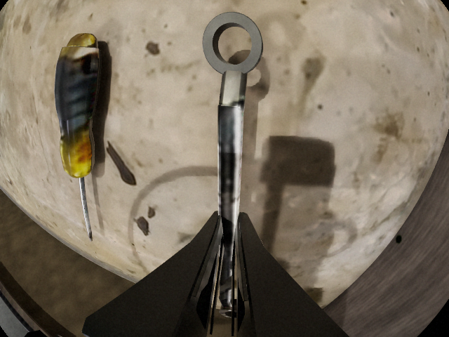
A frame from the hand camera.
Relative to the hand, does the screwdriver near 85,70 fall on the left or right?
left

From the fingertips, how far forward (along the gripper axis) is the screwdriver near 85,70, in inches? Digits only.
1.1

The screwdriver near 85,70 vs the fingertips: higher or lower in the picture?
higher

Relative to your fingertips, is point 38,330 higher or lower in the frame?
lower

